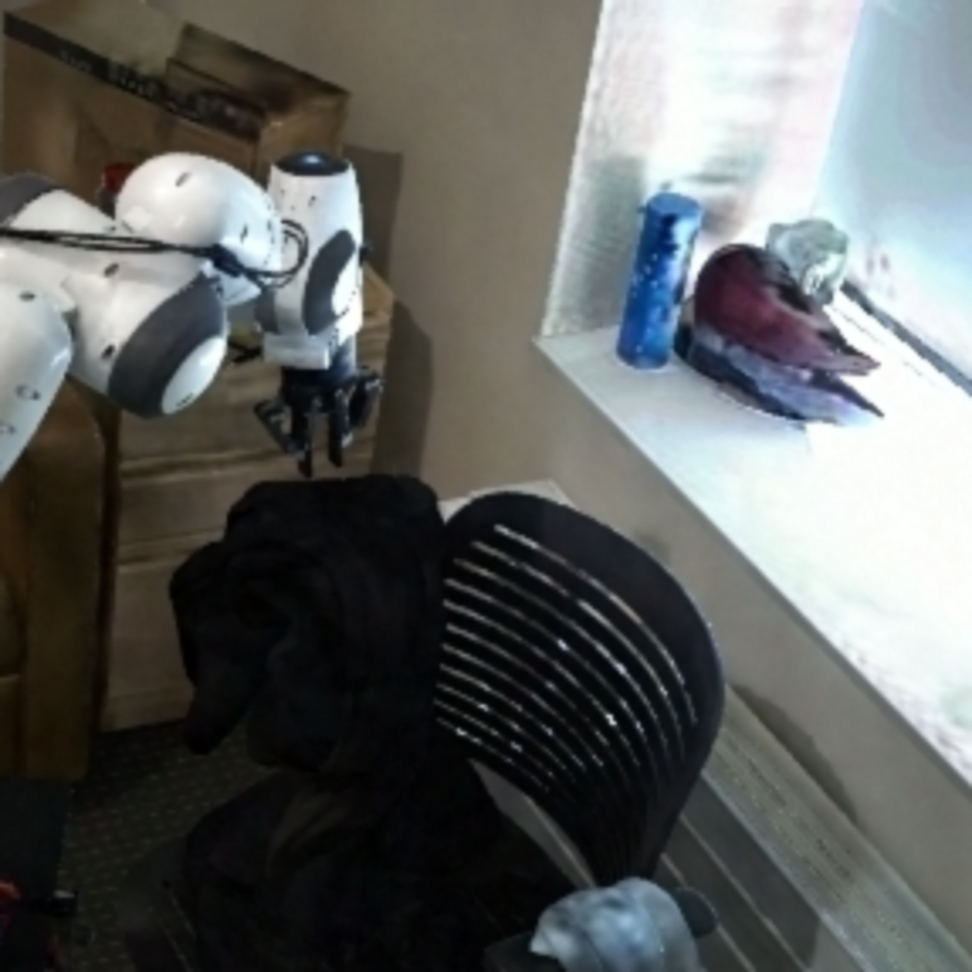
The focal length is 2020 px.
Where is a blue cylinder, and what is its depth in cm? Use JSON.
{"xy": [655, 252], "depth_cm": 252.1}
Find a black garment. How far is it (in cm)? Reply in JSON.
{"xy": [357, 729], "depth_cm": 200.1}
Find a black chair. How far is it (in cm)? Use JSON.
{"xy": [628, 838], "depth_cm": 201.1}
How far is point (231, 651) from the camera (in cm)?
221.4
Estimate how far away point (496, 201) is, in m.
2.730
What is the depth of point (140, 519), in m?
2.872
